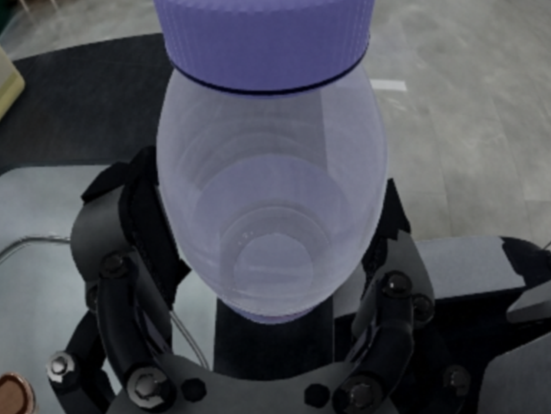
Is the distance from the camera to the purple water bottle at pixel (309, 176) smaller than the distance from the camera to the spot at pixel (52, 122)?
Yes
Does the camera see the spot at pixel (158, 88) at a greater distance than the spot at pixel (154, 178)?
Yes
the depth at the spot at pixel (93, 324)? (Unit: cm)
8.0cm
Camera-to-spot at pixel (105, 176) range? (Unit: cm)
8.4cm
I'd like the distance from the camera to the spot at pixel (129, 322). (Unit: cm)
6.4cm
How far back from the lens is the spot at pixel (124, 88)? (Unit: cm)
29.9cm
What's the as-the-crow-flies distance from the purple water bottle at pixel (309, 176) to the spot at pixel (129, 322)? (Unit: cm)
5.0cm
